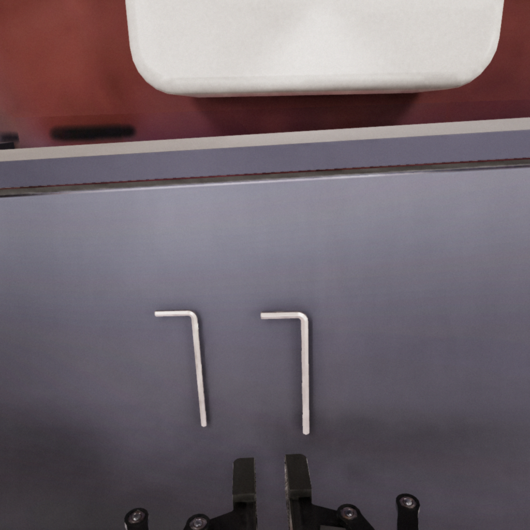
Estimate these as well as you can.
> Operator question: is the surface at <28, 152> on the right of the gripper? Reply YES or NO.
NO.
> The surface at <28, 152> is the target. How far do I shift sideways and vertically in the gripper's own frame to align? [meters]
Move the gripper 0.110 meters left and 0.113 meters up.
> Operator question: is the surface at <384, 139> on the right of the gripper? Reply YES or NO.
YES.
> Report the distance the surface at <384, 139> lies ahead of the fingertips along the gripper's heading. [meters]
Around 0.030 meters to go.
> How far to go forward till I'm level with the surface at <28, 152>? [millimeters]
Looks like 88 millimeters.
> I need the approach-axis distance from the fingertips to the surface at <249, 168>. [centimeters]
Roughly 3.4 centimeters ahead of the tips.
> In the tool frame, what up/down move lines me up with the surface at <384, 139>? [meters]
It's 0.120 meters up in the gripper's frame.
